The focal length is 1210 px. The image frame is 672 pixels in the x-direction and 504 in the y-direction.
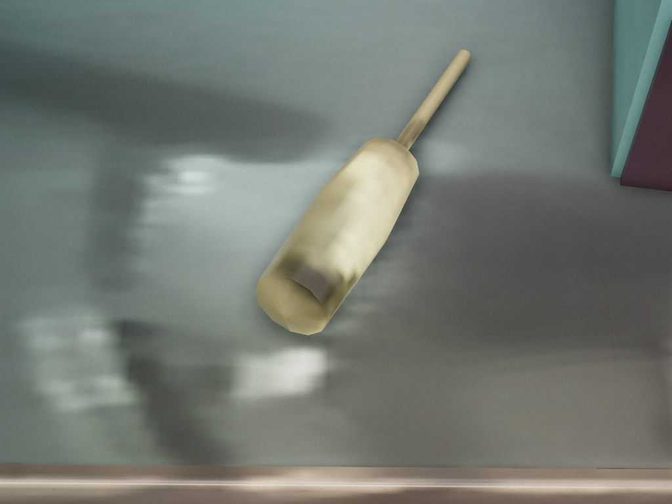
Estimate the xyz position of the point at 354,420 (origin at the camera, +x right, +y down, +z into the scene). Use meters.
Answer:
(0.004, 0.037, 0.265)

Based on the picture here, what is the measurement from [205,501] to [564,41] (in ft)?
0.54

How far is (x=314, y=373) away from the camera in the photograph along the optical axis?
0.893 ft

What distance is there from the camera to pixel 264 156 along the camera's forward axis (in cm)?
31.1

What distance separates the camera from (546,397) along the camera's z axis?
10.59 inches

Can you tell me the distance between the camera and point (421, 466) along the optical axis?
0.849 feet

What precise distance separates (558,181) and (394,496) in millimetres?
96

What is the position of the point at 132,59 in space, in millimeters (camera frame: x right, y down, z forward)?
(-56, -53, 331)

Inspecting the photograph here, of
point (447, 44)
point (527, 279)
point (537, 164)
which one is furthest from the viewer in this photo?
point (447, 44)

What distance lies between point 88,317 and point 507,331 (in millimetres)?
97

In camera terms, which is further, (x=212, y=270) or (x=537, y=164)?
(x=537, y=164)

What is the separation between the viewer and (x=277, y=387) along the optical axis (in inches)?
10.63

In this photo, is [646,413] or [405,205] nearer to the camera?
[646,413]

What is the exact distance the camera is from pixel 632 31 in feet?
0.98

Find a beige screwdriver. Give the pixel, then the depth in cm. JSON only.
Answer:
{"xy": [297, 294], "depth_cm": 26.1}

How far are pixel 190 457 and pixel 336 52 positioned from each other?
0.418ft

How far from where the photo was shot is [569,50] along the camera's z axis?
1.095 feet

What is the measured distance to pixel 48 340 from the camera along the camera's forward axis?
277mm
